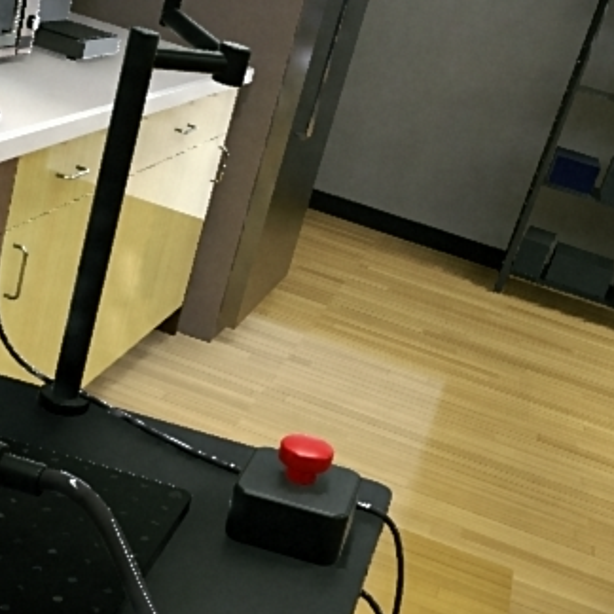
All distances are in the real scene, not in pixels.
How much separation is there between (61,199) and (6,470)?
5.383 feet

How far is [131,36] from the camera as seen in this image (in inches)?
36.33

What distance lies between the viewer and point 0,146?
1.873 meters

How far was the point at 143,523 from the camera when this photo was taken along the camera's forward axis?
839 mm

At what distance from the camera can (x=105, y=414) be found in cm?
103.2

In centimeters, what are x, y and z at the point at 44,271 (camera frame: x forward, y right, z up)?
(234.1, -53.3, 7.2)

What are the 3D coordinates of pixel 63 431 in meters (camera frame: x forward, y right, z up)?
(0.982, -0.209, -0.106)

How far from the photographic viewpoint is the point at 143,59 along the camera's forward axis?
0.926m

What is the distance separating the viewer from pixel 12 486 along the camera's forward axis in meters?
0.727

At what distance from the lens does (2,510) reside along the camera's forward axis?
2.672 ft

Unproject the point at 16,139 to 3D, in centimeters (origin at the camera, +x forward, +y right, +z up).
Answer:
(192.2, -48.1, 27.7)

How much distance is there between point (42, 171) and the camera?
2163mm

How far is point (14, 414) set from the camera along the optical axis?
0.994 meters

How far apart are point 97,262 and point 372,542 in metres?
0.327
